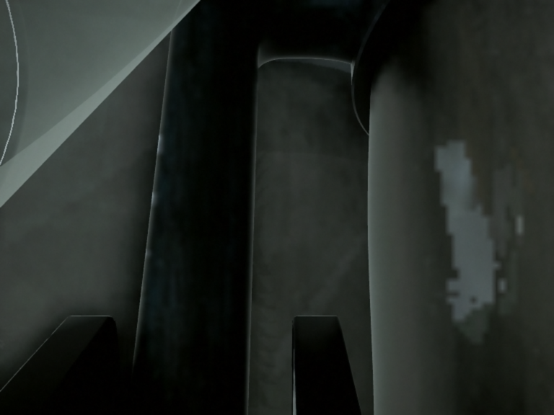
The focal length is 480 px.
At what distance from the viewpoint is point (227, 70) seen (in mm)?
89

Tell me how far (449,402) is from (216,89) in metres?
0.063

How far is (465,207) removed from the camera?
2.75 inches

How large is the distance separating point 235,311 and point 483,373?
0.036 m

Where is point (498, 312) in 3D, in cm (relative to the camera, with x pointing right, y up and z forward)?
(2.8, -1.3, 6.2)

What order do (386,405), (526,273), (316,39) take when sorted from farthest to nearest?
(316,39)
(386,405)
(526,273)

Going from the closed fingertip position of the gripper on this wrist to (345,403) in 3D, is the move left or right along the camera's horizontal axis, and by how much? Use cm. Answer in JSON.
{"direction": "right", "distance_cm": 1.9}

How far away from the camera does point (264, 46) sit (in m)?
0.108

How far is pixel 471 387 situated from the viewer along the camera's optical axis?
0.063 metres

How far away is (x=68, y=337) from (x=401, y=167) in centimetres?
6.2

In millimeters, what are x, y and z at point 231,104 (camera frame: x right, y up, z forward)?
(-8, 19, 87)

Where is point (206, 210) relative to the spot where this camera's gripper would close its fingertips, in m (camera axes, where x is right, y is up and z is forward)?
(0.000, 0.026, 0.001)

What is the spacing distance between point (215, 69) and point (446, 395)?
6.6 cm

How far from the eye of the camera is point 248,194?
3.31 inches

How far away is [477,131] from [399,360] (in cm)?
3.9

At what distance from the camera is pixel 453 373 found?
67 millimetres

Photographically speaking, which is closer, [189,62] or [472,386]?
[472,386]

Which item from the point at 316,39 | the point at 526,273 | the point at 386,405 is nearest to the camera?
the point at 526,273

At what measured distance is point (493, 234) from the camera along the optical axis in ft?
0.213

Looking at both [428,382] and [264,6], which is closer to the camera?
[428,382]

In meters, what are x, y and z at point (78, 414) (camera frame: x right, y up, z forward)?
(-0.026, -0.027, 0.062)

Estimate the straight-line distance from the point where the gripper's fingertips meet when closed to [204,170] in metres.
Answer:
0.033

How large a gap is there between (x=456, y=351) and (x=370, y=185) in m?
0.049

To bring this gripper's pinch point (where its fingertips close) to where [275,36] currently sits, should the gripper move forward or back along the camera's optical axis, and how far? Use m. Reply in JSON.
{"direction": "forward", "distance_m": 0.030}

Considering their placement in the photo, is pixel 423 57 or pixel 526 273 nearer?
pixel 526 273

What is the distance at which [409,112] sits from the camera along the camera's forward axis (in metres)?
0.089

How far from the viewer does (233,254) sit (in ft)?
0.255
